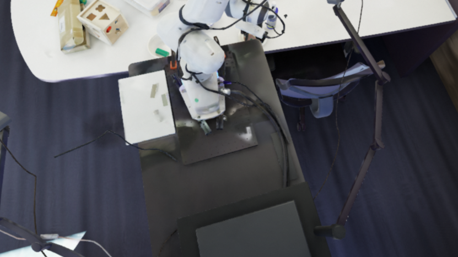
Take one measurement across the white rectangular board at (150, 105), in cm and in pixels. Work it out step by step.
Actual span ≈ 19.4 cm
Endpoints: (121, 111), (170, 102)
Apparent span = √((170 − 121)² + (111 − 102)²) = 50 px
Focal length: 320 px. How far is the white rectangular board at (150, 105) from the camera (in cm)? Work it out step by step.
Depth = focal length × actual span ÷ apparent span = 320 × 19.4 ÷ 50 = 124.2 cm
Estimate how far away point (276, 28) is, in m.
1.721
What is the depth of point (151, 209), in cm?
118.4
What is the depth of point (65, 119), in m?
2.203
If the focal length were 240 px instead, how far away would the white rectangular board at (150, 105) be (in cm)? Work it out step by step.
Depth = focal length × actual span ÷ apparent span = 240 × 19.4 ÷ 50 = 93.1 cm
